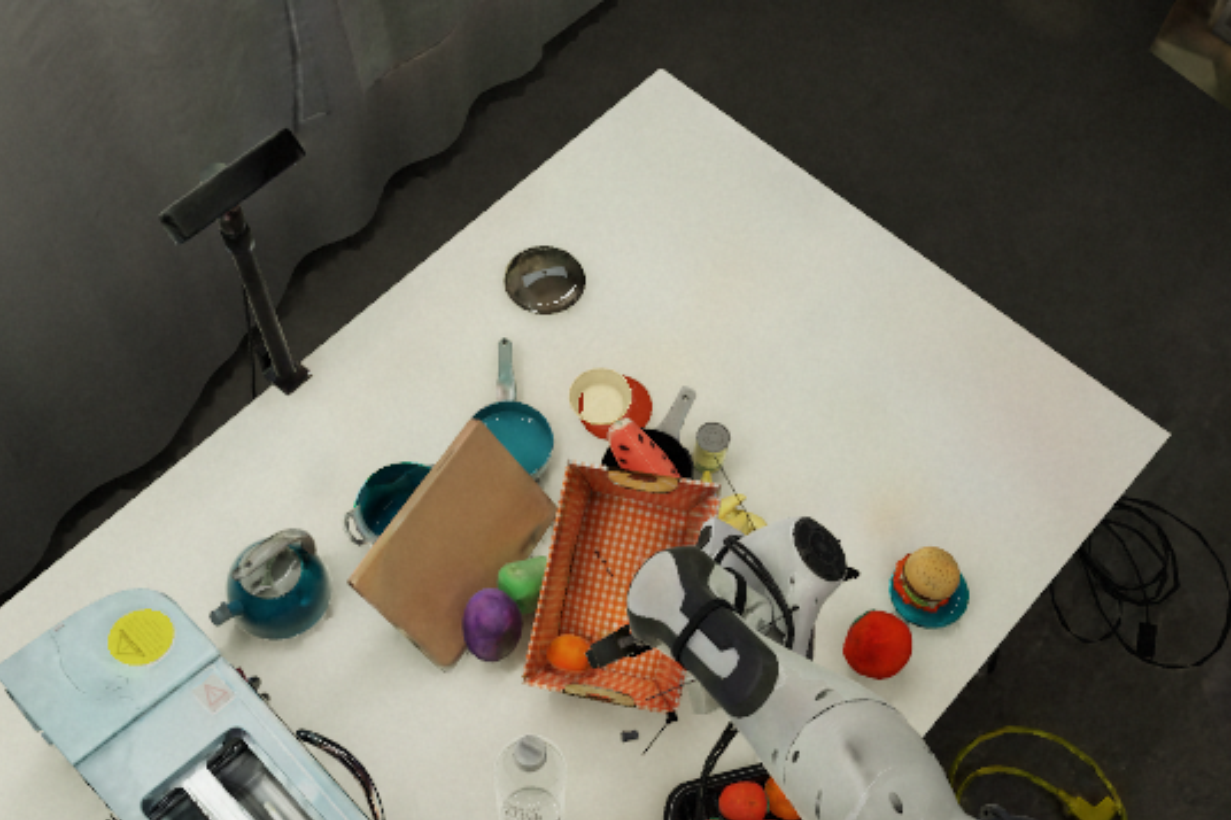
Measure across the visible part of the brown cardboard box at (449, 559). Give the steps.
Actual size ~ 25.1 cm
Opposite edges: (396, 629), (521, 466)
Size in the image = sqrt((521 - 396)**2 + (629 - 466)**2) = 205 px
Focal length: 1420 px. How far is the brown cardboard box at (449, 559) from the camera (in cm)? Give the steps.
Depth = focal length * actual size / size in the image = 1420 * 25.1 / 205 = 173.9 cm
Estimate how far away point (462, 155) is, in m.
2.970
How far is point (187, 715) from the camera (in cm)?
142.9
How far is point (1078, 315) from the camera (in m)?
2.924
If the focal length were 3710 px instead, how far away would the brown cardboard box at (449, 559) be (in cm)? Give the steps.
Depth = focal length * actual size / size in the image = 3710 * 25.1 / 205 = 454.2 cm
